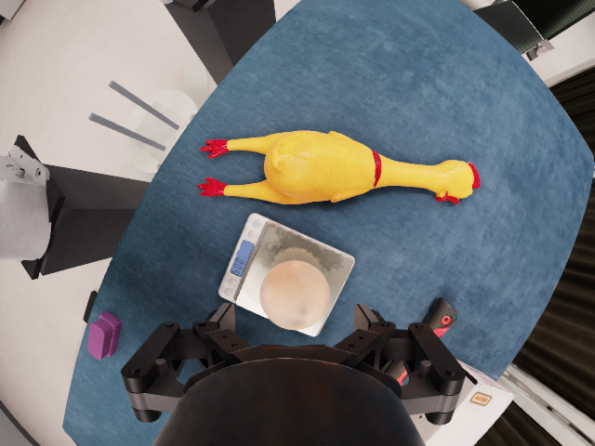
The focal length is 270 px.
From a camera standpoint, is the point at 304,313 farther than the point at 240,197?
No

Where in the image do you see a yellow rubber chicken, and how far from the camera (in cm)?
[321,164], 22.7 cm

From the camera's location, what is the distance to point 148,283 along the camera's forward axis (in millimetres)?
295

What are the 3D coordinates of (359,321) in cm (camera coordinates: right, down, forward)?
(4.1, 6.5, 16.4)

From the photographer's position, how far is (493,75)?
0.916ft

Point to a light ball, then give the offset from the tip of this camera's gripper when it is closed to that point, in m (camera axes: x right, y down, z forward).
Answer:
[289,282], offset (-0.004, -0.019, 0.024)

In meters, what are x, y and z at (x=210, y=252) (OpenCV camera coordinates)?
(-0.099, 0.033, 0.292)

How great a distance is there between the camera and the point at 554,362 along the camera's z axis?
257 mm

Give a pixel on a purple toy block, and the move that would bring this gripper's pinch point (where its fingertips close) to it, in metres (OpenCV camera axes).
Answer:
(99, 344), offset (-0.263, 0.096, 0.076)

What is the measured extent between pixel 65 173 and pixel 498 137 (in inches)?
28.53

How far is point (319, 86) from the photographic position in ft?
0.928

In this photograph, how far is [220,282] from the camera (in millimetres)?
294

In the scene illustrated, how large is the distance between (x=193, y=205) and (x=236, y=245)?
0.228 feet

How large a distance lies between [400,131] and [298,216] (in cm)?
15.7

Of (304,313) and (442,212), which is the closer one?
(304,313)

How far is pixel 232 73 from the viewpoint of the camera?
0.926ft

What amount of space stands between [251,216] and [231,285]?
8.1 centimetres

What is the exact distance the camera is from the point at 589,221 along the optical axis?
30.8 cm

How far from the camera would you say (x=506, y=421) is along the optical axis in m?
0.277

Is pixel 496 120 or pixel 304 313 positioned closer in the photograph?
pixel 304 313
